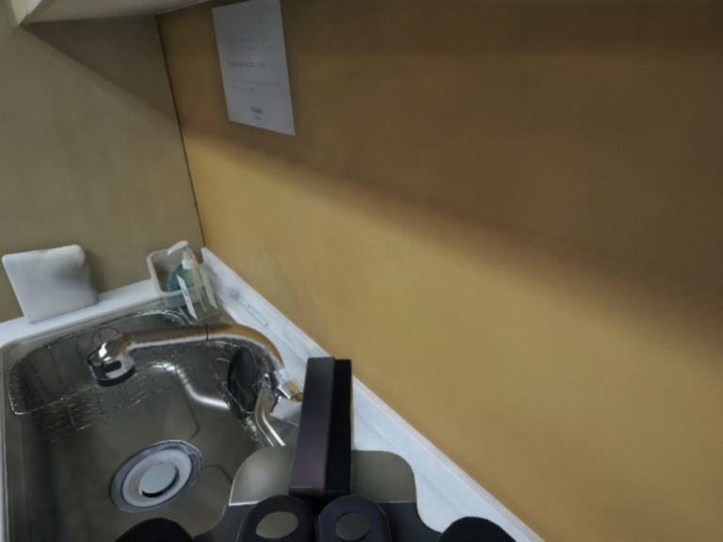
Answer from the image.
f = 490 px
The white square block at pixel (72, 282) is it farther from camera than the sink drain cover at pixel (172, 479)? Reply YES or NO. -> YES
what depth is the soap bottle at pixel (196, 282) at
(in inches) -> 47.8 in
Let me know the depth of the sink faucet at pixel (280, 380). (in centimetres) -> 85.6 cm
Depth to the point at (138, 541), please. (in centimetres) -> 7.7 cm
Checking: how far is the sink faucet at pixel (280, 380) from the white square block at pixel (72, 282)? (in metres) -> 0.767 m
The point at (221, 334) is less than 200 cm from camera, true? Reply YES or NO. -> YES
